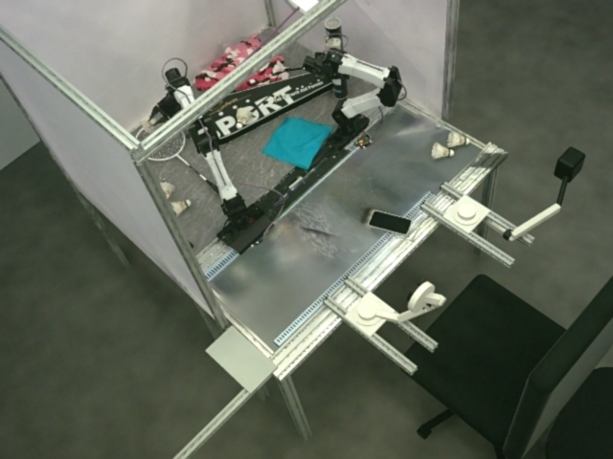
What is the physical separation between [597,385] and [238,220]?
1.428 m

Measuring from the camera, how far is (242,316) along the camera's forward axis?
2530 mm

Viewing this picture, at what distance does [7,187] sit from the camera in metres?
4.038

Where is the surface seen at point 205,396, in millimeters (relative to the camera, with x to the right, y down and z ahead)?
(-456, 754, 3194)

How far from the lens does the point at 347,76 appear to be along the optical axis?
2.772 m

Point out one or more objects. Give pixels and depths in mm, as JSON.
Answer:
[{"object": "teal cloth", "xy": [300, 139], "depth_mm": 2952}, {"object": "phone", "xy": [378, 218], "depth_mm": 2681}]

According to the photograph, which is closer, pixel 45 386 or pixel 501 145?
pixel 45 386

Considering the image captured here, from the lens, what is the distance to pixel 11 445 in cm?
317.9

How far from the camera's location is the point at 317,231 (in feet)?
8.833

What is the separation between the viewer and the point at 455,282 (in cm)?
335.5

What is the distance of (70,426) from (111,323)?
1.706ft

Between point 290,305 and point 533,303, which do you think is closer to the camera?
point 290,305

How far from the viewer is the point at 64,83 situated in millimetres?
1865

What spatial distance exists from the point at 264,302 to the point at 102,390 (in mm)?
1172

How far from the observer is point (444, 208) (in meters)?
2.682

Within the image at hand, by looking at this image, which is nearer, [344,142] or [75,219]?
[344,142]

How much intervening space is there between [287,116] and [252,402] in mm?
1272

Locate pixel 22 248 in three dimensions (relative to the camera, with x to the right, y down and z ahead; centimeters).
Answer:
(-151.8, 10.0, 378.6)
